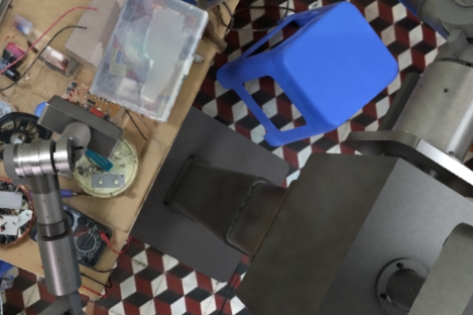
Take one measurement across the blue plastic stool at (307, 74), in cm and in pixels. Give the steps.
True size ≈ 45.8 cm
Endpoints: (255, 116), (369, 26)
Size in the image = √((369 − 255)² + (116 − 26)²) = 145 px
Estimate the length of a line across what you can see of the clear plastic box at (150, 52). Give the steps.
True size ≈ 17.2 cm
Endpoints: (110, 36), (190, 68)
Size in the image = √((190 − 110)² + (68 − 36)²) = 86 px
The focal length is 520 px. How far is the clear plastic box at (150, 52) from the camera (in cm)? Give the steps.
Depth = focal length × true size ÷ size in the image = 520 × 17.2 ÷ 86 = 104.0 cm
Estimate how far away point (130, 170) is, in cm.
116.8
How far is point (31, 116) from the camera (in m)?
1.094
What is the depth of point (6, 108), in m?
1.070
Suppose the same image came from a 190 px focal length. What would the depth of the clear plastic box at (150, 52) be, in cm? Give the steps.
Depth = focal length × true size ÷ size in the image = 190 × 17.2 ÷ 86 = 38.0 cm
